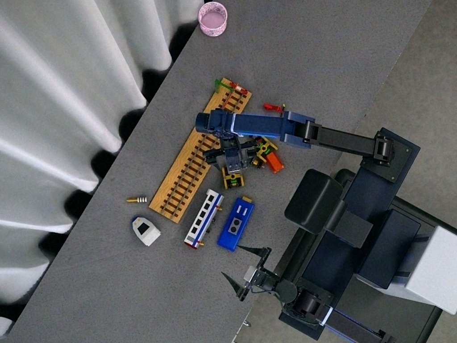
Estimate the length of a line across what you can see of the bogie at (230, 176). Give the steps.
True size ≈ 6.0 cm
Opposite edges: (223, 178), (242, 175)
Size in the image = sqrt((242 - 223)^2 + (178 - 175)^2) = 19 px
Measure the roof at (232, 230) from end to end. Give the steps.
True size ≈ 17.3 cm
Opposite edges: (225, 248), (247, 198)
Size in the image = sqrt((247 - 225)^2 + (248 - 198)^2) = 55 px
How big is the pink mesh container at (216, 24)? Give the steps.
True size ≈ 8.9 cm
Opposite edges: (198, 19), (226, 19)
Size in the image = 226 - 198 = 28 px
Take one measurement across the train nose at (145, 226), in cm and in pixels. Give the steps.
True size ≈ 6.0 cm
Opposite edges: (137, 235), (150, 222)
Size in the image = sqrt((150 - 137)^2 + (235 - 222)^2) = 18 px
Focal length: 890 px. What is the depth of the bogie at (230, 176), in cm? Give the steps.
Distance = focal length * true size / size in the image = 890 * 6.0 / 19 = 281.1 cm
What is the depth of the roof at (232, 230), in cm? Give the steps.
Distance = focal length * true size / size in the image = 890 * 17.3 / 55 = 279.9 cm
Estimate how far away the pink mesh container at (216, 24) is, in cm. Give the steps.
Distance = focal length * true size / size in the image = 890 * 8.9 / 28 = 282.9 cm
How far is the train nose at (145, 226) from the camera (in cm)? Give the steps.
Distance = focal length * true size / size in the image = 890 * 6.0 / 18 = 296.7 cm
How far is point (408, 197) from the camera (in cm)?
363.7
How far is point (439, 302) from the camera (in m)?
2.34
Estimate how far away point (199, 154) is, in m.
2.84
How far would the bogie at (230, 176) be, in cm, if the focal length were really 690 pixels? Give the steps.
Distance = focal length * true size / size in the image = 690 * 6.0 / 19 = 217.9 cm
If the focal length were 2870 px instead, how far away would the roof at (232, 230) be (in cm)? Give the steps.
Distance = focal length * true size / size in the image = 2870 * 17.3 / 55 = 902.7 cm
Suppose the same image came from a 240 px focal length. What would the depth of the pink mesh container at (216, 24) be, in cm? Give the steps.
Distance = focal length * true size / size in the image = 240 * 8.9 / 28 = 76.3 cm
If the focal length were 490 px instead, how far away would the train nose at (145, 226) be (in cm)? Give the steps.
Distance = focal length * true size / size in the image = 490 * 6.0 / 18 = 163.3 cm
